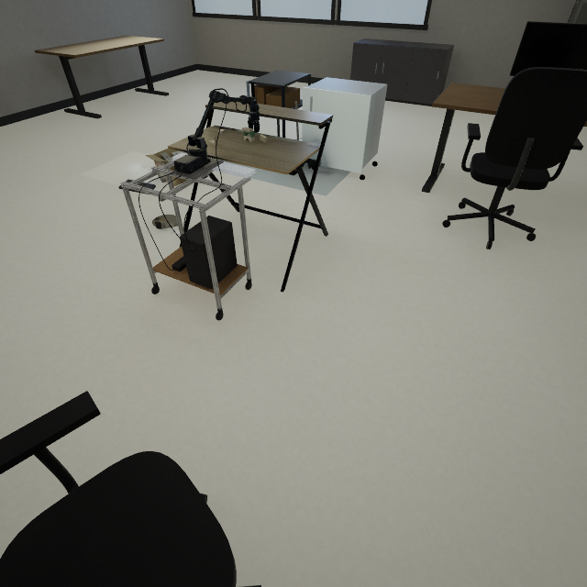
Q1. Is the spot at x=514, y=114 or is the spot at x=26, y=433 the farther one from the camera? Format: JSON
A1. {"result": "spot at x=514, y=114"}

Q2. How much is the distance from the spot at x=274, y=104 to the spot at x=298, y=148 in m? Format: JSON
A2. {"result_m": 1.61}

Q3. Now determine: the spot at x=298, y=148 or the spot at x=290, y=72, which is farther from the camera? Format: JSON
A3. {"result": "spot at x=290, y=72"}

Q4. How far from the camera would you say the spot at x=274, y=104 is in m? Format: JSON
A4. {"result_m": 3.49}

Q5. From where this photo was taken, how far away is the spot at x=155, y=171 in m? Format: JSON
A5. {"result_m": 2.00}

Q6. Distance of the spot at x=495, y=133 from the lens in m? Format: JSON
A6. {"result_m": 2.26}

